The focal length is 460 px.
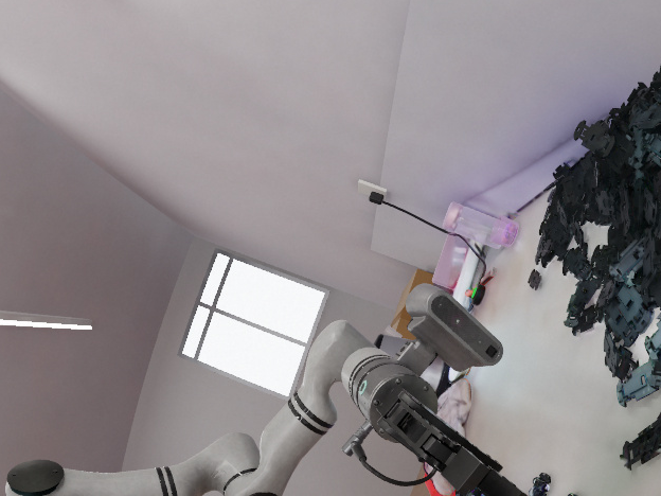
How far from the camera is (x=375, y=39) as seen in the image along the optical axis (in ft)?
2.244

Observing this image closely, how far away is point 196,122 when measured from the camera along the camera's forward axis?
136.6 cm

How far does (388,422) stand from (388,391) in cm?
9.1

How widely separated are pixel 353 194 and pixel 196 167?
0.793m

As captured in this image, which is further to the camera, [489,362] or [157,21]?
[157,21]

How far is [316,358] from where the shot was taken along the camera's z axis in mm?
497

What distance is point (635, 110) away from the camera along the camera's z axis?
1.311 feet

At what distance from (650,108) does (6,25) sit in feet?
5.110

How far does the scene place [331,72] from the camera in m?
0.832

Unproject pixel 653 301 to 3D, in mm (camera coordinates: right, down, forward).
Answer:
(297, 45, 353)

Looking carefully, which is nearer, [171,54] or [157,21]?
[157,21]

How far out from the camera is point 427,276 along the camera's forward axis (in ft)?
6.579

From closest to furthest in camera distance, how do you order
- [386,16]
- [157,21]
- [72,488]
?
[72,488], [386,16], [157,21]

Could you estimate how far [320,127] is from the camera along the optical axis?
1.090 meters

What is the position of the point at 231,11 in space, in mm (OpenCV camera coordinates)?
(-188, -416, 741)

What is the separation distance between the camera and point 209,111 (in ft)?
4.088

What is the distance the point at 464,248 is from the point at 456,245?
0.028 metres
